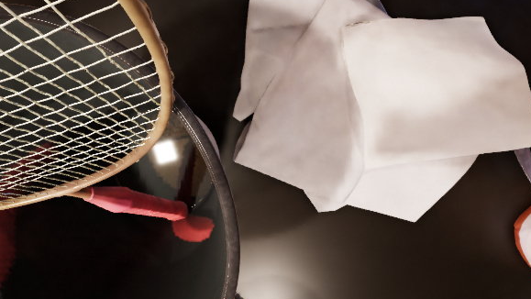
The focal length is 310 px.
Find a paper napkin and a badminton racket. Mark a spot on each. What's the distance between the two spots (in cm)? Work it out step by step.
Paper napkin: pixel (473, 112), depth ≈ 33.1 cm
Badminton racket: pixel (132, 204), depth ≈ 32.3 cm
Offset across the image ≈ 37.1 cm
Depth offset = 33.1 - 32.3 = 0.8 cm
Distance = √(offset across the image² + depth offset²) = √(37.1² + 0.8²) = 37.1 cm
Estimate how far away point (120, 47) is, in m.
0.162
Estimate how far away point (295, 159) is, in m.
0.406
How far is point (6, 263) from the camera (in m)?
0.309
